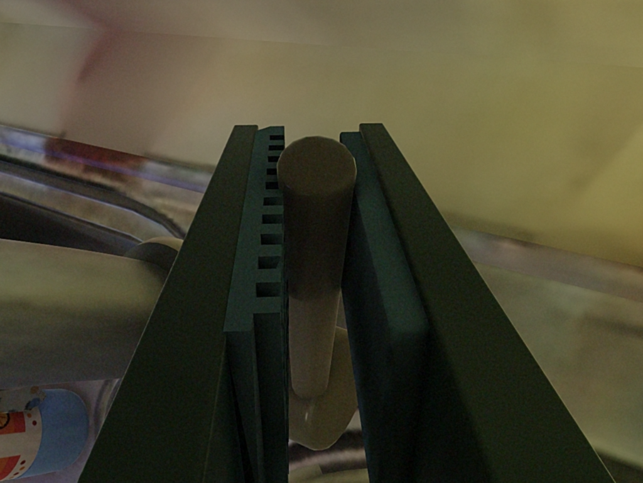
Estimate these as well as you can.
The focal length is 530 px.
camera proximity the spot at (42, 421) vs the spot at (470, 377): The spot at (470, 377).
distance camera to the spot at (625, 409): 0.18m.
farther-by the spot at (154, 205) vs the spot at (302, 455): 0.06m.
